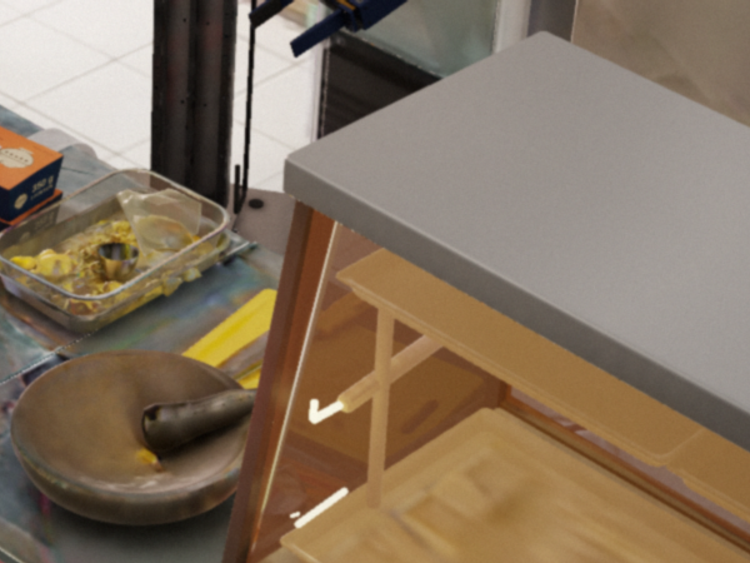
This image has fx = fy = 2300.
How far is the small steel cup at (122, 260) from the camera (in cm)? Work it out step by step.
Physical size ~ 5.1 cm
Endpoints: (99, 260), (137, 260)
Apparent size = 137 - 99 = 38 px
Depth = focal length * physical size / apparent size = 2300 * 5.1 / 38 = 308.7 cm
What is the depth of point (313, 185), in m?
2.244
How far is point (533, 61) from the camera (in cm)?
246.3
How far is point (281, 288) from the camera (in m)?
2.344
